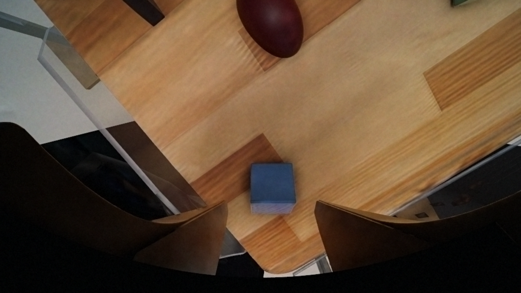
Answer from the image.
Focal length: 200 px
fingertips → the point at (200, 183) (mm) ... 55
tool tip to the blue block at (273, 177) (mm) ... 19
TCP approach distance the point at (501, 143) (mm) ... 34
the point at (428, 157) fingertip range (mm) ... 119
